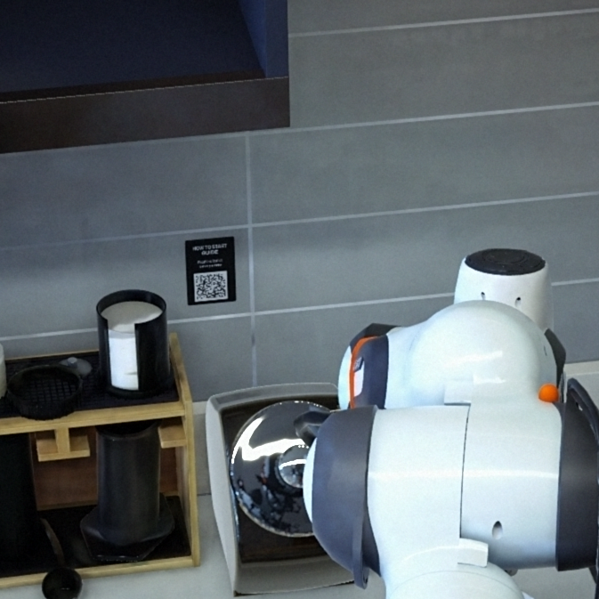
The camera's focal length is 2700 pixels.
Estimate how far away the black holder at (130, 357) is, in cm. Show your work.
Real size ≈ 10.9 cm
Edge pixels: (135, 289), (135, 400)
Size in pixels = 400 - 289 = 111 px
Depth = focal length · real size / size in pixels = 2700 · 10.9 / 111 = 265.1 cm
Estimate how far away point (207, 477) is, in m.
2.797
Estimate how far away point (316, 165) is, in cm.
264.8
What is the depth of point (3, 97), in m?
2.183
